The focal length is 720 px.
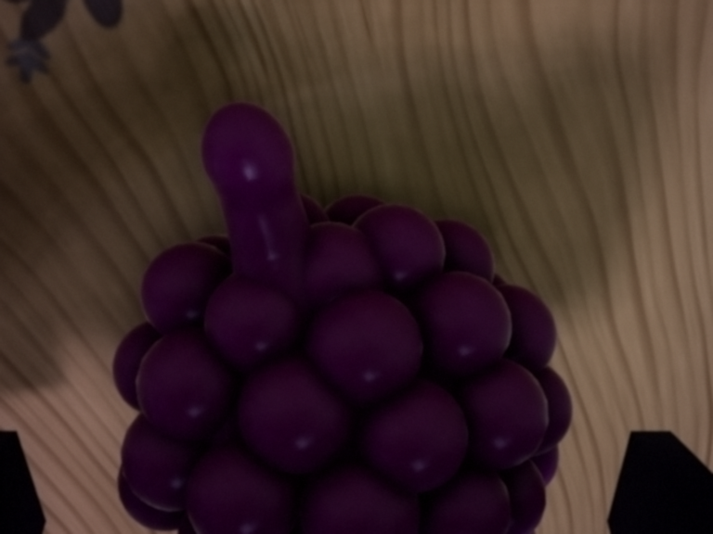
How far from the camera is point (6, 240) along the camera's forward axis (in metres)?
0.12

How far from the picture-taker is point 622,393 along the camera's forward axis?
168 mm

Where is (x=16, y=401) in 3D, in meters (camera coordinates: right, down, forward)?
(-0.065, 0.026, 0.137)

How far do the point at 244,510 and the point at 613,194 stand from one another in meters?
0.09

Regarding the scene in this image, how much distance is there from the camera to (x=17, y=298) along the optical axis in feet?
0.41

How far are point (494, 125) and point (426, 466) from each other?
6.6cm

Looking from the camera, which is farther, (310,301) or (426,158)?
(426,158)

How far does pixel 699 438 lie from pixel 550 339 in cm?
10.6

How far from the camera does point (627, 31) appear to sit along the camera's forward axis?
4.66 inches

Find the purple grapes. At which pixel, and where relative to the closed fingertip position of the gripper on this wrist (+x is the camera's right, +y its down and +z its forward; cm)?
(278, 430), offset (-0.4, -1.4, -2.9)

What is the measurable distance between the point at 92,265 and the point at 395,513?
0.07 metres

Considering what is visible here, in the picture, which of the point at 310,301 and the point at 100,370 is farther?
the point at 100,370

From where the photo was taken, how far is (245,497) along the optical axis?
0.08m

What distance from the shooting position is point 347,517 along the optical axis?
0.08 m

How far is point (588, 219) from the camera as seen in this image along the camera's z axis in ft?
0.46

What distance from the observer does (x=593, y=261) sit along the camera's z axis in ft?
0.48

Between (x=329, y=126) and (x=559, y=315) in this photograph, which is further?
(x=559, y=315)

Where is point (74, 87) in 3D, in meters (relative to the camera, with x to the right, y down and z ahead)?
(-0.040, -0.025, 0.102)
